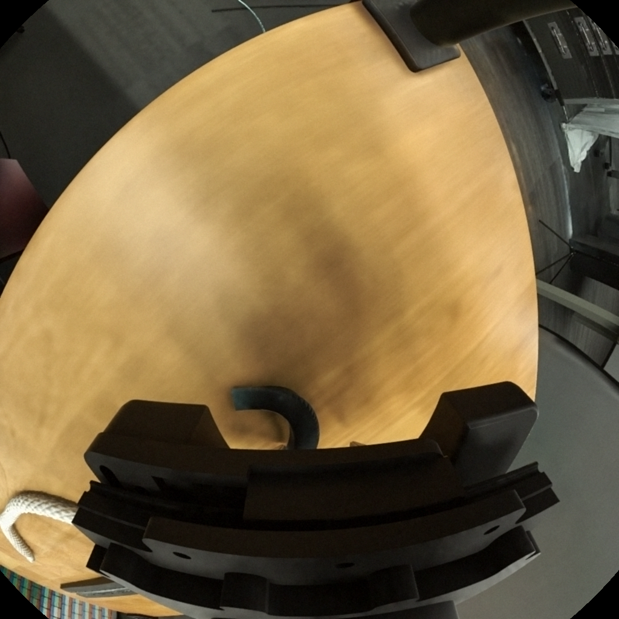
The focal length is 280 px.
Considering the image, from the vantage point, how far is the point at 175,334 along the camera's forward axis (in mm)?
112

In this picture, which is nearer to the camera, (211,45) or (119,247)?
(119,247)

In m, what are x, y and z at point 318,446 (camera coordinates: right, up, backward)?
(0.006, -0.089, -0.167)

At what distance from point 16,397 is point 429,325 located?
252mm

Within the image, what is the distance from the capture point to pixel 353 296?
131mm

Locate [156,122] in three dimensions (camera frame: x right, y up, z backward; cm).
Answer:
(-5.7, 7.0, -7.7)

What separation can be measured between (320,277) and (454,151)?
99 mm

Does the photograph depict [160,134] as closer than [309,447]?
Yes

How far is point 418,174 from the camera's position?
116 millimetres

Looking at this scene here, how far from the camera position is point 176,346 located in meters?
0.114

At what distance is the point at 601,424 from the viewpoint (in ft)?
1.191

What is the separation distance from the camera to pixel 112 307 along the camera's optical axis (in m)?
0.098

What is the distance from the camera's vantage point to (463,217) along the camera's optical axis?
0.133m

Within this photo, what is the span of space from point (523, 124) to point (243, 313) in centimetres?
170.7

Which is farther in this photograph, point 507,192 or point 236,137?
point 507,192

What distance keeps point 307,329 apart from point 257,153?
0.080 m

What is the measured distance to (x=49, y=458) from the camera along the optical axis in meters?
0.111
